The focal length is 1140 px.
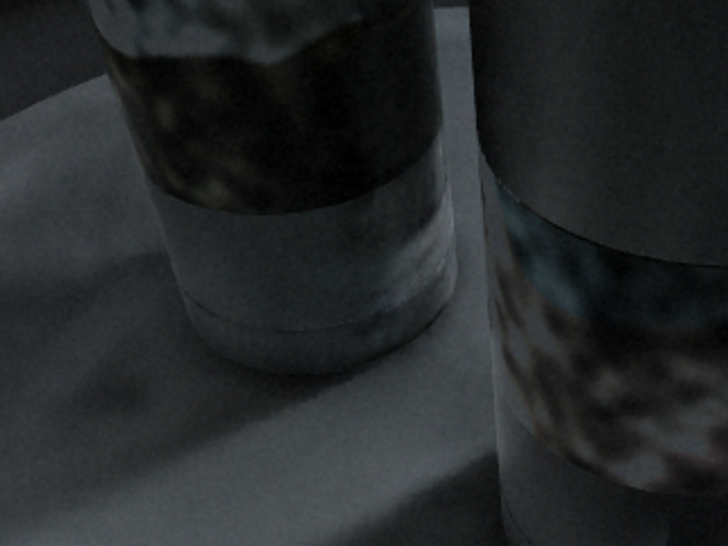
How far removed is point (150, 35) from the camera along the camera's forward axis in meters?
0.161

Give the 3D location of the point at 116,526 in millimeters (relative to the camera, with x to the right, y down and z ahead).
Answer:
(-38, 40, 180)

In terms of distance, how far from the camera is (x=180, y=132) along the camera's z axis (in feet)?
0.559

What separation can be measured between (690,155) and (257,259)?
0.316 feet

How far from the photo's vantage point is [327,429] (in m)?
0.190

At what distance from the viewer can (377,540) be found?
0.172 m

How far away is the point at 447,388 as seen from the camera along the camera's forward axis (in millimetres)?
193

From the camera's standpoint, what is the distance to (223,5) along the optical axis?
0.154m

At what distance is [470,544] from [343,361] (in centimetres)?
4.3

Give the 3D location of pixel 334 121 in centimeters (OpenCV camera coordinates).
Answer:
(-0.4, -2.1, 16.7)

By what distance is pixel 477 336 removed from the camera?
202 mm

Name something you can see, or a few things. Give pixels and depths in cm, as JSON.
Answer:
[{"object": "grinder", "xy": [305, 225], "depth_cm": 17.8}]

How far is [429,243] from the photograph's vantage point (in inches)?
7.64
